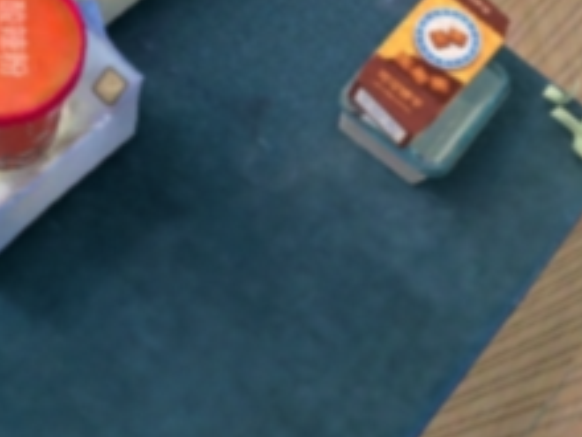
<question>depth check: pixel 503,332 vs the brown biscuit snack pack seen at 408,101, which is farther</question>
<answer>Looks like pixel 503,332.</answer>
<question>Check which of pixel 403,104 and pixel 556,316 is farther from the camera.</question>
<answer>Looks like pixel 556,316.</answer>
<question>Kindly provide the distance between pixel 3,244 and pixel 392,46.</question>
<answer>Close to 37.4 cm.</answer>
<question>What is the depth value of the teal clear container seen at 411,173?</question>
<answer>82.2 cm from the camera.</answer>
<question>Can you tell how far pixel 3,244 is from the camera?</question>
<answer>Looks like 72.8 cm.</answer>
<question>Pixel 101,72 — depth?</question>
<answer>That's 71.1 cm.</answer>
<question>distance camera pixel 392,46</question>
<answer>Around 79.0 cm.</answer>
